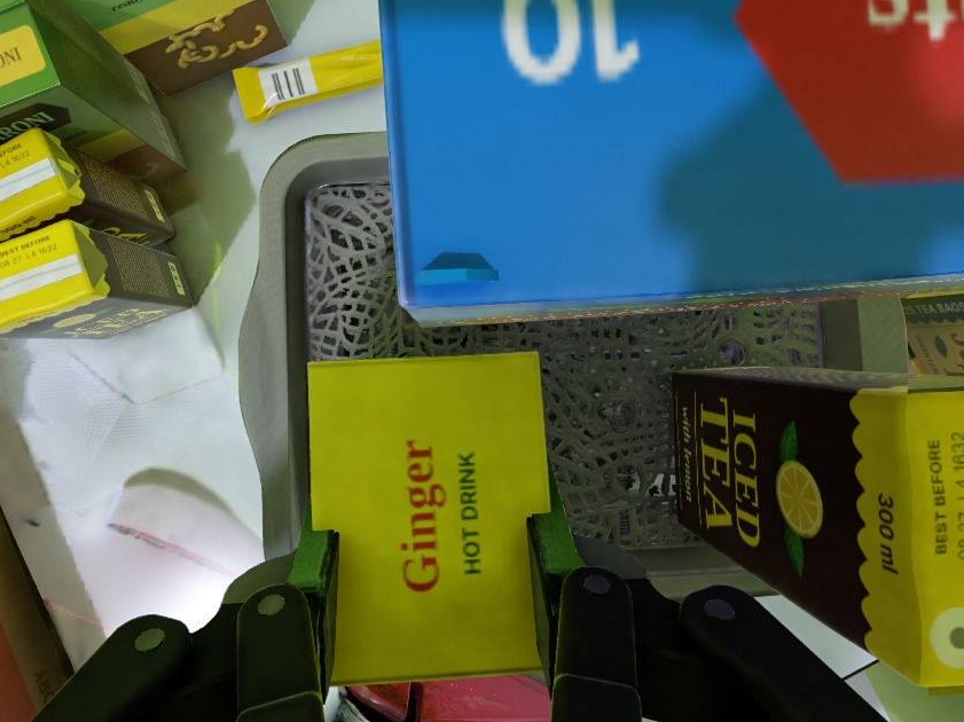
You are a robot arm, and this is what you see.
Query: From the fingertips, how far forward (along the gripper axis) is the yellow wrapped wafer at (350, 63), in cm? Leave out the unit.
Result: 30.6
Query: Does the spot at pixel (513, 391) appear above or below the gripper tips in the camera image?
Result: above
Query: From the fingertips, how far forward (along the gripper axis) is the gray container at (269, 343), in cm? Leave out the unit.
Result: 9.5
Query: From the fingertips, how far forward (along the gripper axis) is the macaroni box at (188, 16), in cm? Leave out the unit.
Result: 26.2
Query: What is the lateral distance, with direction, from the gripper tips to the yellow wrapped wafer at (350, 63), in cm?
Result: left 4.7
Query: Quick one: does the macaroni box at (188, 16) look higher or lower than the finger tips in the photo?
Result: higher
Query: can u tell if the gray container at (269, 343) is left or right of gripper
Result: left
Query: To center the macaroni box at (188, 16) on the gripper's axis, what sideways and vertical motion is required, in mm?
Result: left 131 and up 129
